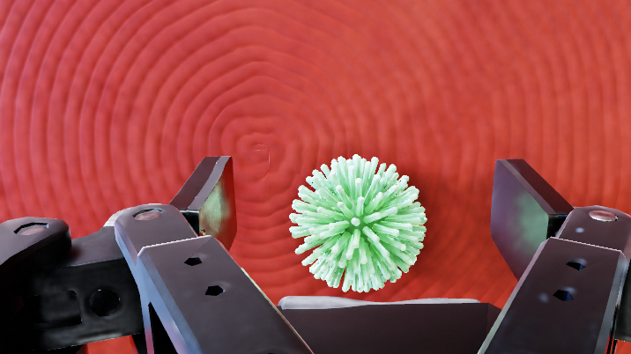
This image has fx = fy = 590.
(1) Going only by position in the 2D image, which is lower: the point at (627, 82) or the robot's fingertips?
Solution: the robot's fingertips
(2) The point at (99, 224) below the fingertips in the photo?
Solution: yes
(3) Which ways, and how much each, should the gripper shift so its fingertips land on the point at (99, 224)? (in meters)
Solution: left: 0.080 m, then down: 0.019 m, then forward: 0.017 m
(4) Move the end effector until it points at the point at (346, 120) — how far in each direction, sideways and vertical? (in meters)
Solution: left: 0.004 m, then up: 0.012 m
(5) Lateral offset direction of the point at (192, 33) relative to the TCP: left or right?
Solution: left
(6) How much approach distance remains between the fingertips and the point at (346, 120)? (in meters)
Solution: 0.023 m
